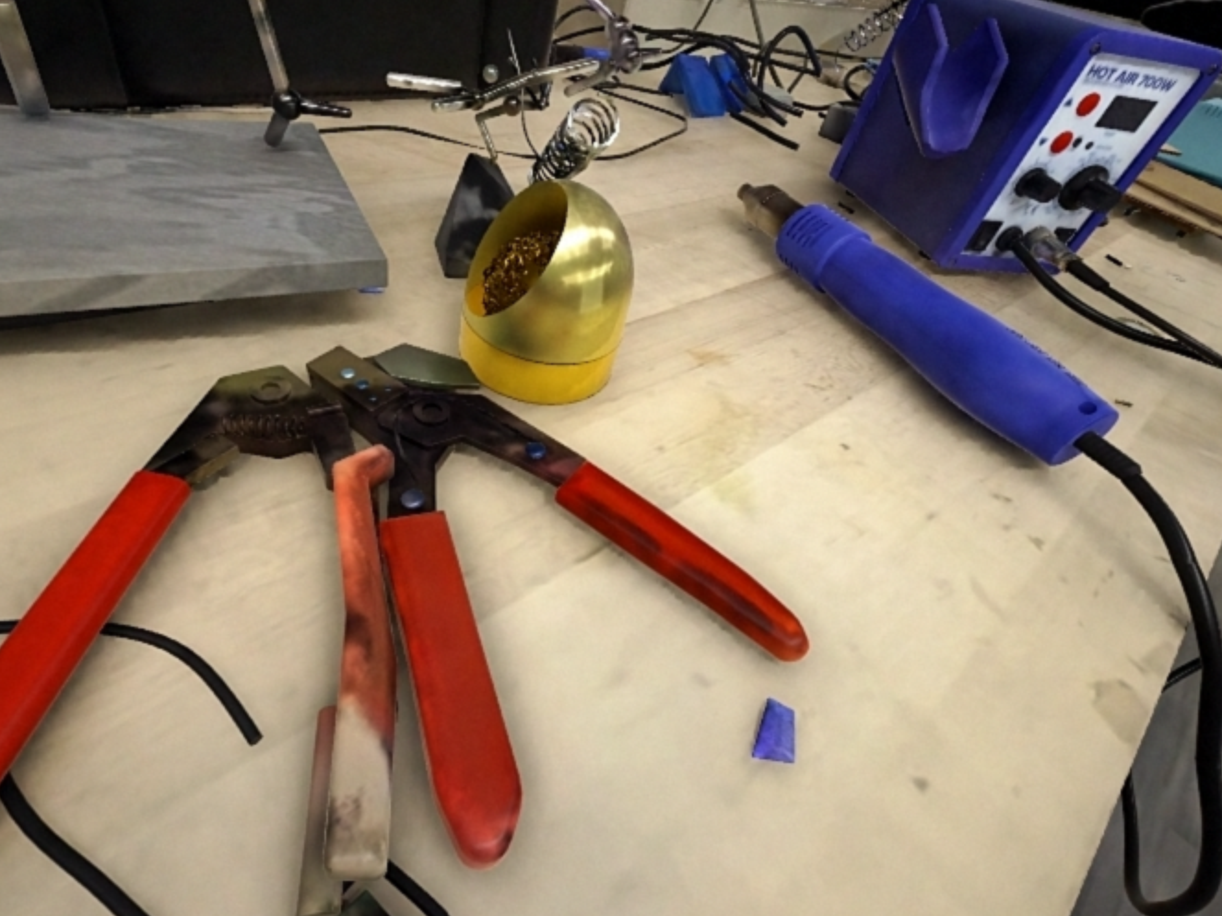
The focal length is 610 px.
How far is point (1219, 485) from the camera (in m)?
0.281
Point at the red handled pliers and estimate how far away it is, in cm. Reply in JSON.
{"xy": [423, 581], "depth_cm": 16.1}
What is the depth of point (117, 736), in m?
0.135
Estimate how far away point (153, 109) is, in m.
0.375
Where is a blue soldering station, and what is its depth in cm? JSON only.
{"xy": [1016, 131], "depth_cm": 34.7}
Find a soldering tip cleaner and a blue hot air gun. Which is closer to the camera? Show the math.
Soldering tip cleaner: at (553, 341), depth ≈ 22.0 cm
Blue hot air gun: at (1058, 432), depth ≈ 24.4 cm
Comparison: 22.0 < 24.4
Closer: soldering tip cleaner
